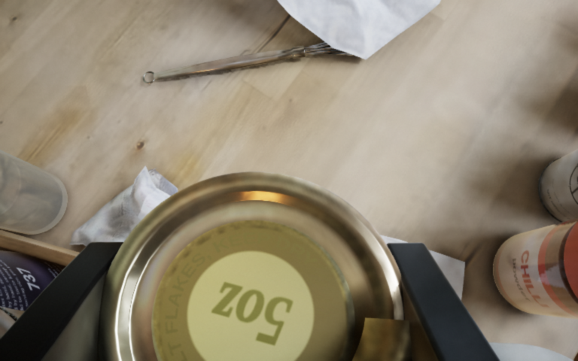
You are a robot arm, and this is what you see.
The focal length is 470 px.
Q: fingertip offset to the metal utensil located at (x=227, y=65) in gripper frame? Report lengths in inches. A rough figure will do.
Answer: 2 to the left / 1 up / 11 forward
